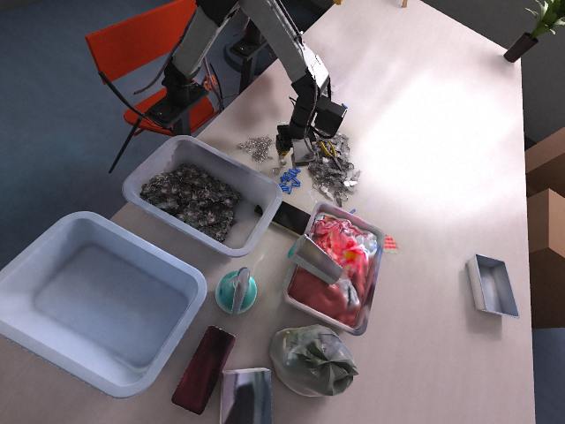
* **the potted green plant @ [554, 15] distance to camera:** 1430 millimetres
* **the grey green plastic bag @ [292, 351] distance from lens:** 505 millimetres
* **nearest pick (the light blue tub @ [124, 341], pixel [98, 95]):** the light blue tub @ [124, 341]
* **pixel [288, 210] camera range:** 753 millimetres
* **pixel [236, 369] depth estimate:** 560 millimetres
